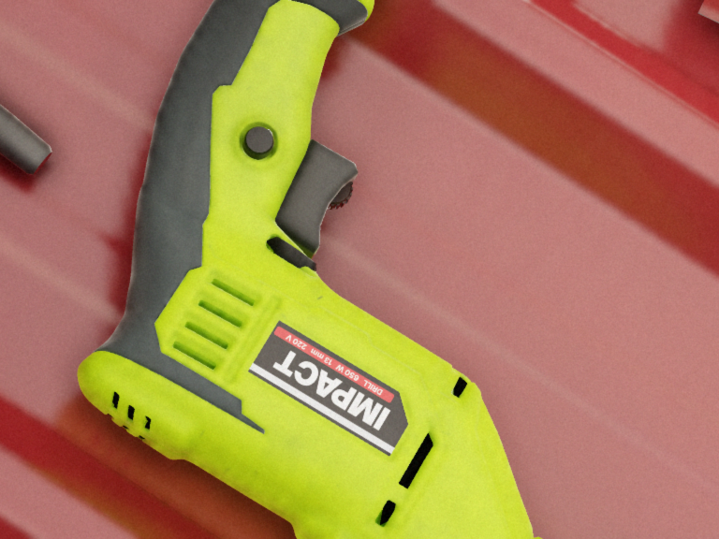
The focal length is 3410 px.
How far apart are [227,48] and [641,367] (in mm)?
205

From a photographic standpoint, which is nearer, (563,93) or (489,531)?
(489,531)

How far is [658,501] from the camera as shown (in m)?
1.301

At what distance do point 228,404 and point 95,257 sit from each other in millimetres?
103

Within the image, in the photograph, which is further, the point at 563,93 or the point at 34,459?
the point at 563,93

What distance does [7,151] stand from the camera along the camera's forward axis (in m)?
1.275

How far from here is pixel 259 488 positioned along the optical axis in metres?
1.227

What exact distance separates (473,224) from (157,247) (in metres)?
0.143

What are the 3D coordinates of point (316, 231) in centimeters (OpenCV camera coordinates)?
(-1.6, -1.4, 125.8)

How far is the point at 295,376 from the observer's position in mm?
1216

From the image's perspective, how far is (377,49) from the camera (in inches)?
52.16

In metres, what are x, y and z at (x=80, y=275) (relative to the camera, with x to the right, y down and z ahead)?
(-0.105, 0.002, 1.279)

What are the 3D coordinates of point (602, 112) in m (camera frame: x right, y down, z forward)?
(0.094, -0.060, 1.313)

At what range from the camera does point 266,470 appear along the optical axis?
47.92 inches

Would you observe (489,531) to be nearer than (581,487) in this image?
Yes

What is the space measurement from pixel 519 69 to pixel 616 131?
45 mm

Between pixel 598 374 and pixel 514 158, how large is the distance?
91 mm

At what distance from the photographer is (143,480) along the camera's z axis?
1261 mm

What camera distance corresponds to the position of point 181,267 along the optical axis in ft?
4.028

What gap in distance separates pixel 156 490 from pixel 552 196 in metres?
0.197

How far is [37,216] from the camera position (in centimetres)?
128.2
